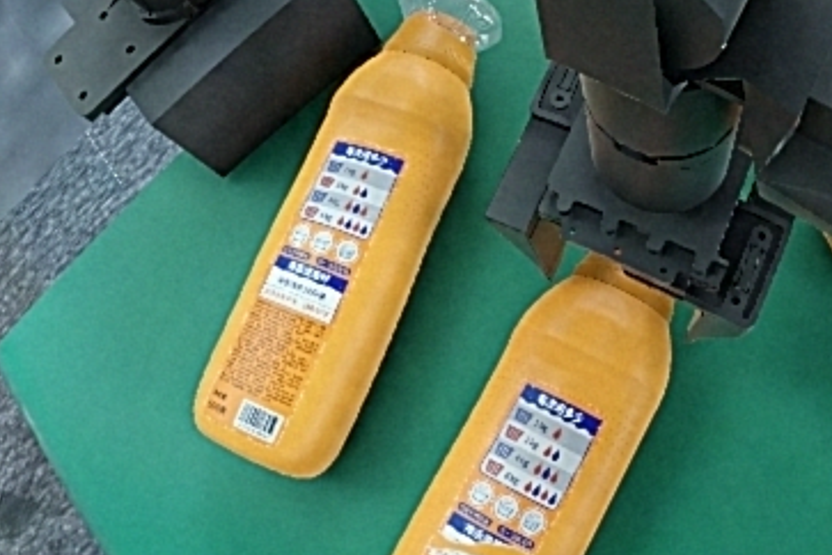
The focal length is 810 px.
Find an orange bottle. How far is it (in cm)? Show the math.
Pixel: (574, 381)
Opposite edges: (444, 459), (591, 539)
Apparent size = √((591 - 444)² + (539 - 459)²) = 167 px
Actual size ≈ 8.3 cm
Distance = focal length × actual size / apparent size = 810 × 8.3 / 167 = 40.3 cm
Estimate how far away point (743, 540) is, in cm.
39.1
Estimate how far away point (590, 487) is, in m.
0.369
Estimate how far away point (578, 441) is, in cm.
37.1
